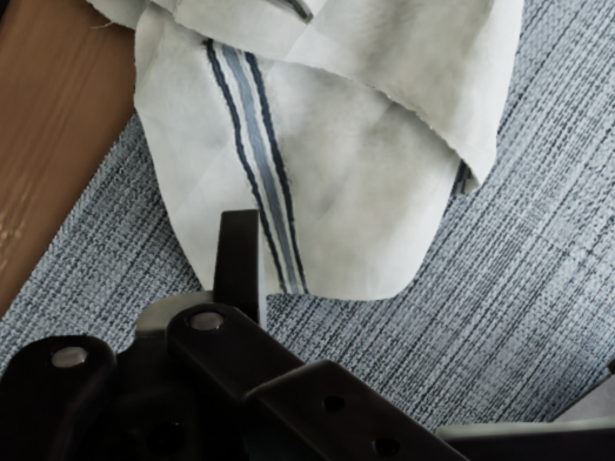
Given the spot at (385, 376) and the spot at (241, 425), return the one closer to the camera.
The spot at (241, 425) is the nearer one.
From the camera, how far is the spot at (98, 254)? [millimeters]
362 mm or so.
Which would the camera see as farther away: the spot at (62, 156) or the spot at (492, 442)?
The spot at (62, 156) is more distant.
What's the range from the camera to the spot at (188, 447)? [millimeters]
Approximately 119 mm.
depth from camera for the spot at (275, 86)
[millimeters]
I'd estimate 317 mm.
